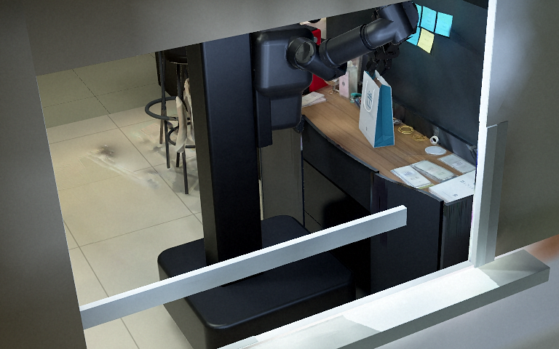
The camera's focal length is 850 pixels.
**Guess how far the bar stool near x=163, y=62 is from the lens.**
It's roughly 15.2 ft from the lens.

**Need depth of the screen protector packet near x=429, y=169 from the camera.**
Its depth is about 9.8 ft.

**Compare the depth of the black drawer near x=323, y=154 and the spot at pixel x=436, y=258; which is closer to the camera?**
The spot at pixel x=436, y=258 is nearer.

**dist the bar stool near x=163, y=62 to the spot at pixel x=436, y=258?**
I get 7.8 ft.

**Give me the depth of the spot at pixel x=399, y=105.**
11.0 ft.

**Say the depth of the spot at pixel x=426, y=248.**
The camera is 9.2 ft from the spot at pixel x=426, y=248.

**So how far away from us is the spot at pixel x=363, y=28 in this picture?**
Depth: 8.3 ft.

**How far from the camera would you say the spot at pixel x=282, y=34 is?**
It's about 9.0 ft away.

